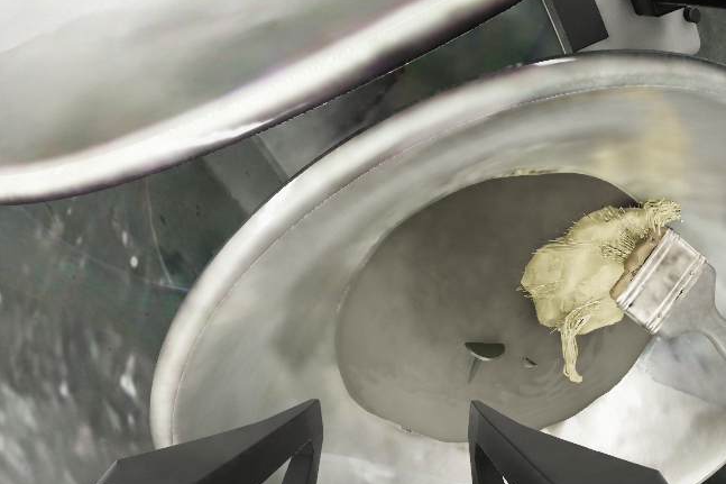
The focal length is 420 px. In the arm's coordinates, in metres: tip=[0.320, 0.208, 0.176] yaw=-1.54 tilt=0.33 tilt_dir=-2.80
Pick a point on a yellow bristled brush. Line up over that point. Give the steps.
Yellow bristled brush: pixel (571, 299)
Going straight down, the gripper lands at: (382, 278)
Offset right in the picture: about 0.088 m
Offset up in the picture: about -0.008 m
Picture right, in the arm's axes = (cos(yaw), sin(yaw)) = (cos(-1.54), sin(-1.54)) = (0.031, -1.000)
Picture up, in the arm's axes = (-sin(yaw), cos(yaw)) = (1.000, 0.031)
Move = offset right * picture right + offset up * picture up = 0.088 * (0.031, -1.000) + (-0.008) * (1.000, 0.031) = (-0.005, -0.088) m
New position = tip + move = (0.320, 0.208) + (-0.005, -0.088) = (0.315, 0.120) m
Length of the move = sqrt((-0.005)^2 + (-0.088)^2) = 0.088 m
Lined up before moving (within 0.02 m)? 0.088 >= 0.02, so no
